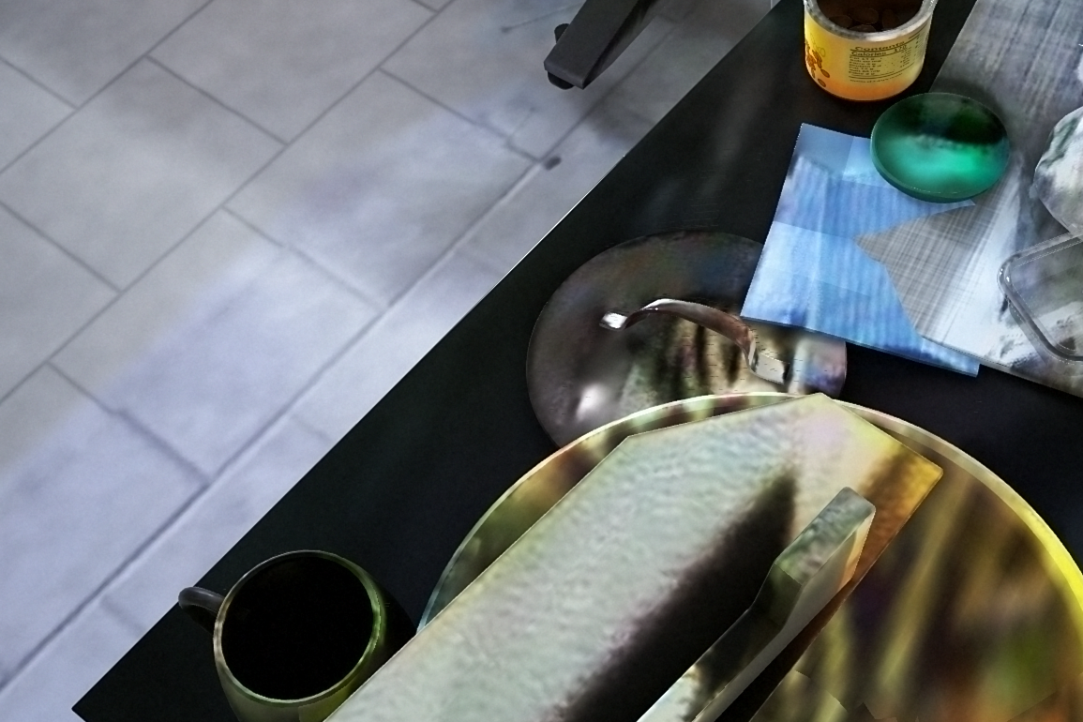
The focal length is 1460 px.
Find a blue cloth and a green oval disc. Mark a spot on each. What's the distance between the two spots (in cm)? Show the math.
Blue cloth: pixel (847, 289), depth: about 87.6 cm
Green oval disc: pixel (928, 157), depth: about 92.6 cm
Offset in the image plane: about 10.6 cm
Depth offset = 92.6 - 87.6 = 5.0 cm
Total distance = sqrt(offset in the image plane^2 + depth offset^2) = sqrt(10.6^2 + 5.0^2) = 11.7 cm
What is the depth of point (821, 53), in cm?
95.0
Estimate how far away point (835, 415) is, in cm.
66.4
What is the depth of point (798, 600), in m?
0.58
